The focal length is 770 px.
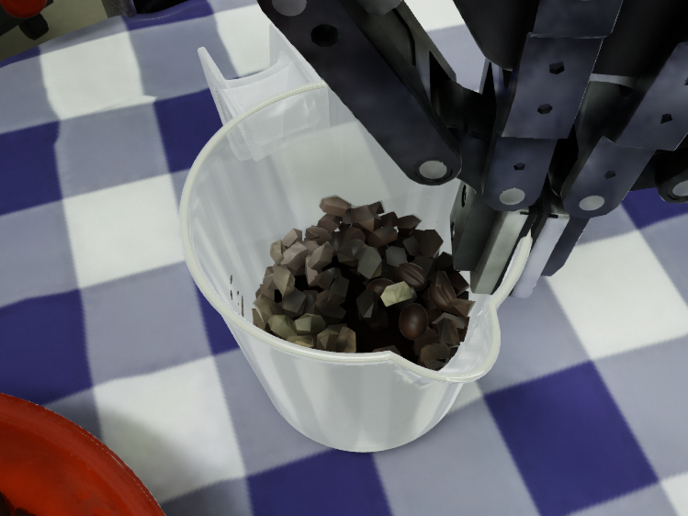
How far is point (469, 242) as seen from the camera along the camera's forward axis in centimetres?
18.4

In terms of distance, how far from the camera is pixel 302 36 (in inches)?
5.06

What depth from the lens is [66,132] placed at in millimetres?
321

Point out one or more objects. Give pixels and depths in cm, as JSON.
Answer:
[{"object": "coffee bean", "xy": [409, 274], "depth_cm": 22.6}]

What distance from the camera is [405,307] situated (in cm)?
22.2

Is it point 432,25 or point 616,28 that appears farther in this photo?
point 432,25

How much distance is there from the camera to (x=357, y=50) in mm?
131

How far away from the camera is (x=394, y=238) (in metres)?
0.235

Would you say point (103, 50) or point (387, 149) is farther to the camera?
point (103, 50)

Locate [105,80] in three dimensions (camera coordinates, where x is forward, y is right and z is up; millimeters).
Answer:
(338, -105, 78)

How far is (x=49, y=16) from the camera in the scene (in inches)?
59.61

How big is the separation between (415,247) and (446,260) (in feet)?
0.041

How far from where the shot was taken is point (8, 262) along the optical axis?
285mm

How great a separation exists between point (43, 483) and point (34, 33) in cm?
140.2

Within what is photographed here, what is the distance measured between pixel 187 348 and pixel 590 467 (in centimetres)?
13.7

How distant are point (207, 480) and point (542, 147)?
15.1 cm

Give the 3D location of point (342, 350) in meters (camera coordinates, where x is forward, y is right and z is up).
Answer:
(0.210, -0.001, -0.025)

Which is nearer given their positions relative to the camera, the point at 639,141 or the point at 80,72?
the point at 639,141
